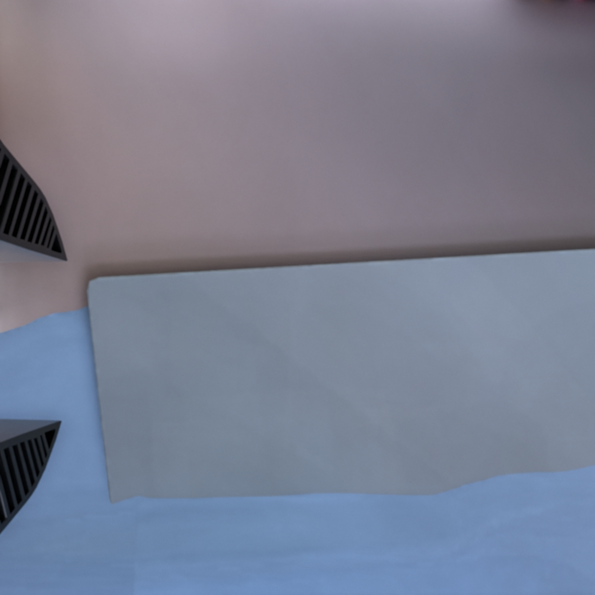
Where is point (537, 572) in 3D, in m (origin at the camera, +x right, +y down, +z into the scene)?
(0.079, 0.090, 0.231)

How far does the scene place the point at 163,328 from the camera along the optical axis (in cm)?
21.6

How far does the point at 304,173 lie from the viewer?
0.230m

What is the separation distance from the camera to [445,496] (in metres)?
0.230

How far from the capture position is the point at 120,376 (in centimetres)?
21.4

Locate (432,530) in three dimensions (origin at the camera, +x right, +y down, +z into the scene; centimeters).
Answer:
(4.3, 7.5, 22.7)

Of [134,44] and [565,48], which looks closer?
[134,44]

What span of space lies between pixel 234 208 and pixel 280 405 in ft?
0.210

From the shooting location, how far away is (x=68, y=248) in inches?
8.54

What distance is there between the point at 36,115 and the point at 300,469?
136 mm

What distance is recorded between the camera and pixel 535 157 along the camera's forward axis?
0.245 m

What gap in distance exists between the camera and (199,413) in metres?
0.218

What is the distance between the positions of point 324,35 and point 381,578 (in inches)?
6.88

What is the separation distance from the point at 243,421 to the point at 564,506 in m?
0.111

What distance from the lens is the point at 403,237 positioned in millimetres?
236

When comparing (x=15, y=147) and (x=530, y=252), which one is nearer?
(x=15, y=147)

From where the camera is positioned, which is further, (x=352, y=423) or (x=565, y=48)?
(x=565, y=48)
